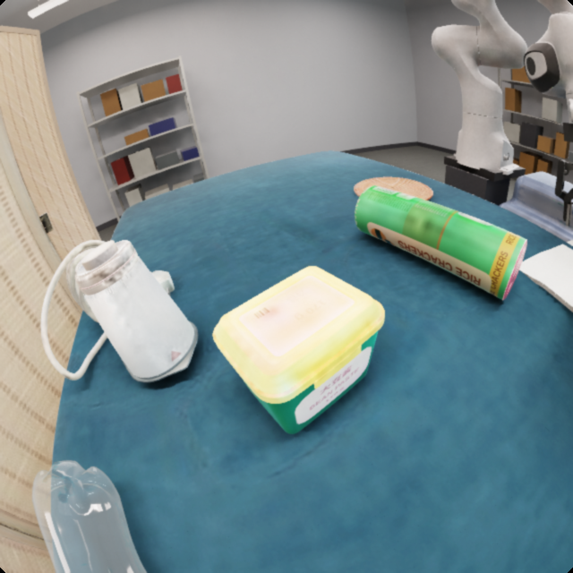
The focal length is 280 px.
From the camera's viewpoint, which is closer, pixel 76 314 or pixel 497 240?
pixel 497 240

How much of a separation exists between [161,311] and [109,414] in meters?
0.109

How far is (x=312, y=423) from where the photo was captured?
0.169 meters

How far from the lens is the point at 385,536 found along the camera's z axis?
100mm

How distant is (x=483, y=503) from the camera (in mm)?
97

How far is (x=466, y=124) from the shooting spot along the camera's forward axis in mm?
507

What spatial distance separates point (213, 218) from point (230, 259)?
0.170 metres

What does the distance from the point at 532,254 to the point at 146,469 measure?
478 mm

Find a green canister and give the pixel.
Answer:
(431, 237)

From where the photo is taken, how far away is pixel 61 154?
828 mm

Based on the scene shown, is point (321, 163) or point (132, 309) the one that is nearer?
point (132, 309)

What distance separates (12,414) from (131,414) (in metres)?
0.354

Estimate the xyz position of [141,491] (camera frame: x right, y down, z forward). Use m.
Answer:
(-0.100, 0.140, 0.134)

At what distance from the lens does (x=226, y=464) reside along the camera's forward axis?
15.1 centimetres

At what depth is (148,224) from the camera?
0.547 m

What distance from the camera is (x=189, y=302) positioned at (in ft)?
0.973

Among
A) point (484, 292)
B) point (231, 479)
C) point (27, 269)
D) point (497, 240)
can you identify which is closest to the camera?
point (231, 479)

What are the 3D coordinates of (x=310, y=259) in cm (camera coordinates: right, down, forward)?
(2.8, -3.3, 32.8)

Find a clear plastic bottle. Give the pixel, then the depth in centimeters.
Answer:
[83, 515], 7.9 centimeters

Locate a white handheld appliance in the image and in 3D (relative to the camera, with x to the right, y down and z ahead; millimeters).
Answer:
(157, 342), at (-97, 42, 189)
